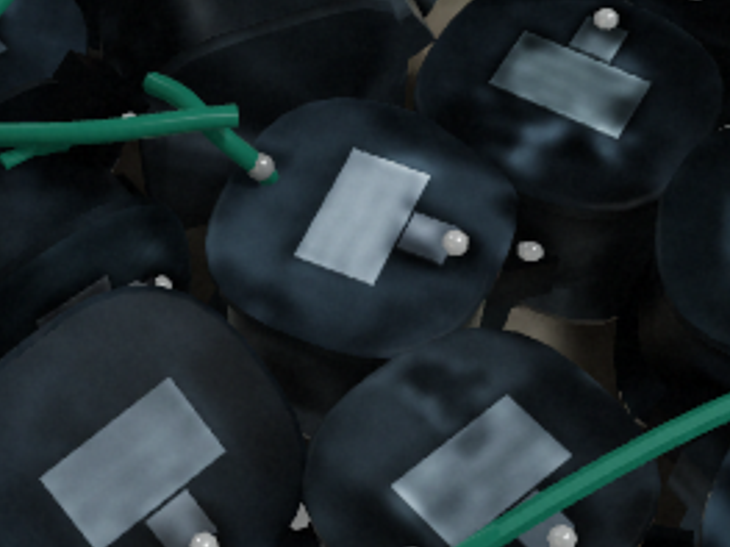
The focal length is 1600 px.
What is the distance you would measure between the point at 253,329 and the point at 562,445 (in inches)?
1.49

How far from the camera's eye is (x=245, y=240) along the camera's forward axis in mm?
178

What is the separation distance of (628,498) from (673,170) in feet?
0.140

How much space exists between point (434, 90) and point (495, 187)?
16 mm

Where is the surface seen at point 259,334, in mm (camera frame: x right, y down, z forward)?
(-12, 7, 180)

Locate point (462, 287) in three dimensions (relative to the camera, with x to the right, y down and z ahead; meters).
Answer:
(0.010, 0.002, 0.176)

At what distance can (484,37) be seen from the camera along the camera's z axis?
19.7 centimetres

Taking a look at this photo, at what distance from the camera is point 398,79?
19.9cm

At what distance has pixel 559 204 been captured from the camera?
7.24 inches

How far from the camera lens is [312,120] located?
0.188m

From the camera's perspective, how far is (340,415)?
0.545 ft

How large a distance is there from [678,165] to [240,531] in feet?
0.220

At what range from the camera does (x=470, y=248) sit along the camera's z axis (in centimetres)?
17.9

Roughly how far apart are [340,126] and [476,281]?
0.026 meters

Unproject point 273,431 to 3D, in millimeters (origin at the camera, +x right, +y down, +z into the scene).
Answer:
(-9, 16, 162)

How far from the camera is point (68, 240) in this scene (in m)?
0.166

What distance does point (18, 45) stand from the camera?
193 mm
